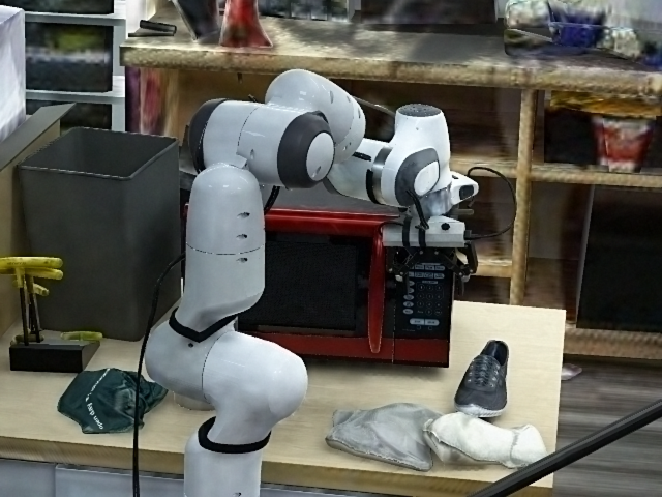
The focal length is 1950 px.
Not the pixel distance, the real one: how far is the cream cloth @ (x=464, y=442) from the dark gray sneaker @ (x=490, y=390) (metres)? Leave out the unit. 0.22
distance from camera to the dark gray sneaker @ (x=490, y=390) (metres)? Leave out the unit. 3.30
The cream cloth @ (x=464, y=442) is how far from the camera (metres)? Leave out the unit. 3.09
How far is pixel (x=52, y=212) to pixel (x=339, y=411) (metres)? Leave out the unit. 0.67
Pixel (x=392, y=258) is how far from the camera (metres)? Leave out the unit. 3.23
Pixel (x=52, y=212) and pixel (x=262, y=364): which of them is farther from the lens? pixel (x=52, y=212)
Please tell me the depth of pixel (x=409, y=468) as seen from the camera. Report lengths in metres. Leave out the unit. 3.09
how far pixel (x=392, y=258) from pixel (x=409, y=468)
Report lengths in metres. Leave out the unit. 0.36
